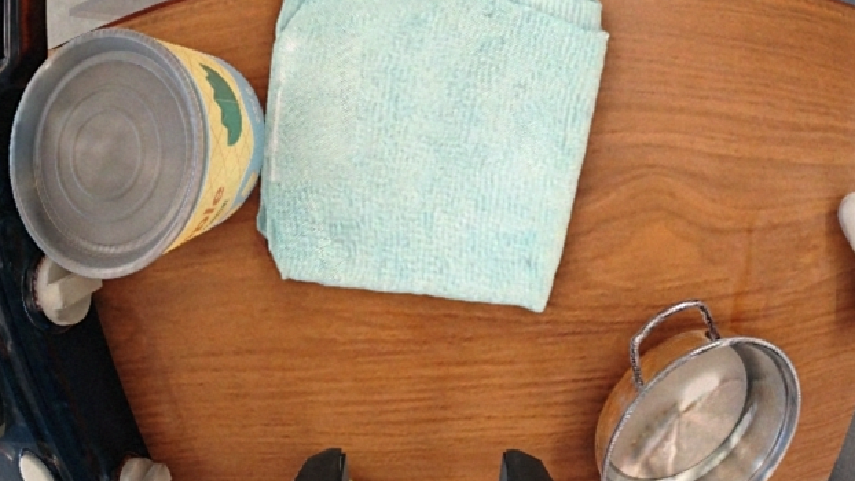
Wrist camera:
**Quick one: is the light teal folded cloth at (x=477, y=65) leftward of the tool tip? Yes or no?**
No.

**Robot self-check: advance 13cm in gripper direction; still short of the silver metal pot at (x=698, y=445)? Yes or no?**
No.

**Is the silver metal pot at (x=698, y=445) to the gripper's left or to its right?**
right

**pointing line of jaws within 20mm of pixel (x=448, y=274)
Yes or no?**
No.

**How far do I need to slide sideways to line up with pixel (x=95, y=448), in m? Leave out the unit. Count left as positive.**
+0.132

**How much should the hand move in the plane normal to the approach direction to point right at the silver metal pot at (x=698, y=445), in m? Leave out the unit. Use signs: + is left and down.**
-0.133, +0.037

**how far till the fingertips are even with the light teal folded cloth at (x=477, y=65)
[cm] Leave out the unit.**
4.8

